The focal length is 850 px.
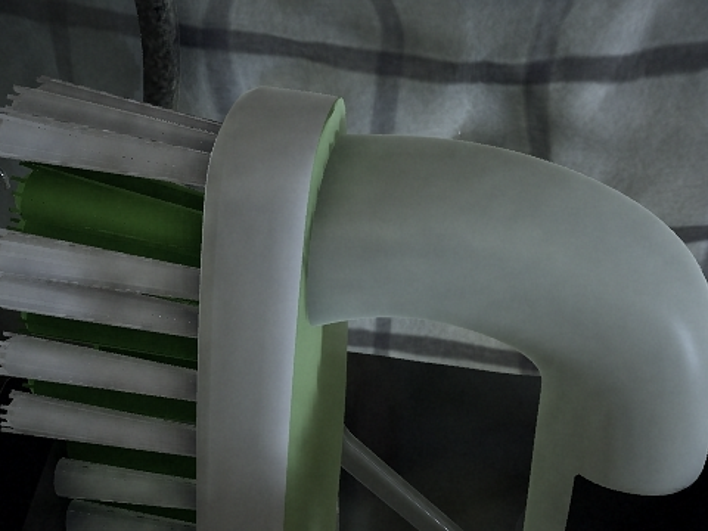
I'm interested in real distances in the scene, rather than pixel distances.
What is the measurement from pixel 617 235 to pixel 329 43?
0.121 meters

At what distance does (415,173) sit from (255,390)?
0.072 feet

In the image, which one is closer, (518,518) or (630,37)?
(630,37)

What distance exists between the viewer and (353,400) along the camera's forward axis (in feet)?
0.866

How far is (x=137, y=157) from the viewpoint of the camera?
0.070 m

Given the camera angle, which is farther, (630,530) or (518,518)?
(518,518)

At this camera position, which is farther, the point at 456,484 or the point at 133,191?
the point at 456,484

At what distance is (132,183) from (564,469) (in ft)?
0.155

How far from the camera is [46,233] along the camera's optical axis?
7.6cm

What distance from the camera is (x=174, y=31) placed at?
0.546 ft

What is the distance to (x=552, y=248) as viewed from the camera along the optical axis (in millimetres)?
65

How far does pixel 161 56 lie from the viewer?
166 millimetres

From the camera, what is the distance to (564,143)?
0.171m

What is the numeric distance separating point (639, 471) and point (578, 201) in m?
0.025

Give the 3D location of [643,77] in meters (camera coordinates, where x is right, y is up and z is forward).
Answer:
(0.055, 0.036, 0.160)

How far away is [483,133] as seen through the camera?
0.177 meters

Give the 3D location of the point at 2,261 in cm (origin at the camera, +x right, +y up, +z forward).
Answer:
(-3.0, 0.0, 7.2)
